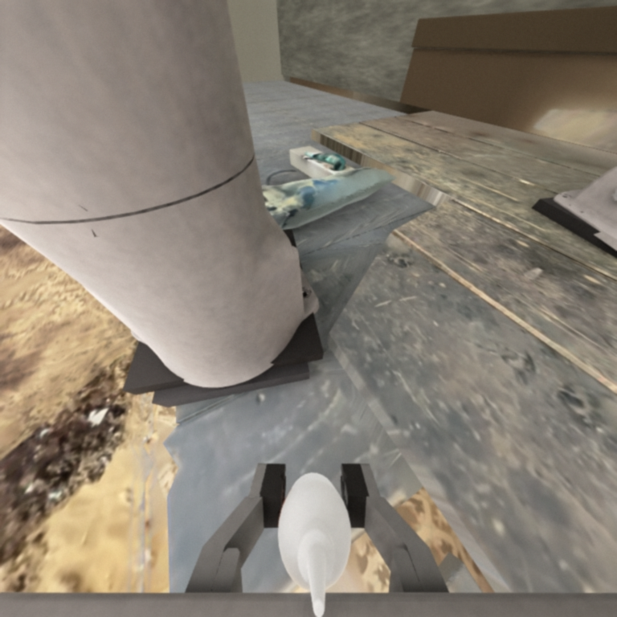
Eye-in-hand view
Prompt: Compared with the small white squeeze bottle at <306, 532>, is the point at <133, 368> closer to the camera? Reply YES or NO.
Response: NO

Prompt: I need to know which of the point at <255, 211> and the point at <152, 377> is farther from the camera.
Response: the point at <152, 377>

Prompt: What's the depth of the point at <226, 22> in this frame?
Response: roughly 0.062 m

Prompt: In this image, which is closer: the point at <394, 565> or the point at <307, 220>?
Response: the point at <394, 565>

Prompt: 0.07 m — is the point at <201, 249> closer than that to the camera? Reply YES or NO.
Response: NO

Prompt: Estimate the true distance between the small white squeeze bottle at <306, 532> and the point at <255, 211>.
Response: roughly 0.132 m

